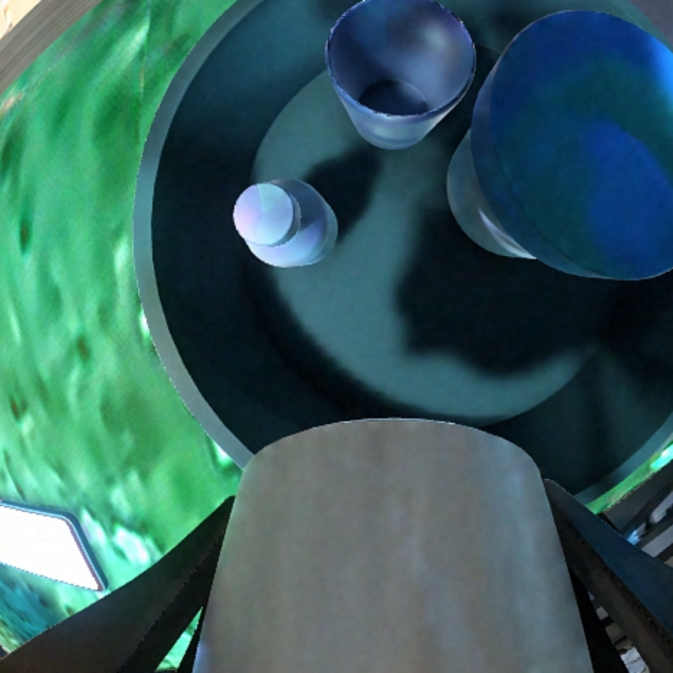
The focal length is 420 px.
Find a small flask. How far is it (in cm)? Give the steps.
Pixel: (304, 220)
Endpoints: (277, 179), (294, 265)
Apparent size = sqrt((294 - 277)^2 + (265 - 179)^2) = 88 px
Actual size ≈ 3.4 cm
Depth = focal length * actual size / apparent size = 420 * 3.4 / 88 = 16.2 cm
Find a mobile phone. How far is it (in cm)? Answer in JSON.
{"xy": [20, 527], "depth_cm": 20.7}
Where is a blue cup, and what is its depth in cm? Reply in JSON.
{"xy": [384, 53], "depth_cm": 17.6}
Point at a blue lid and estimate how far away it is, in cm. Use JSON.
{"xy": [583, 124], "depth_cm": 10.2}
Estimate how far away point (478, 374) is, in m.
0.22
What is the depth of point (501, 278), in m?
0.21
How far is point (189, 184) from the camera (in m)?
0.16
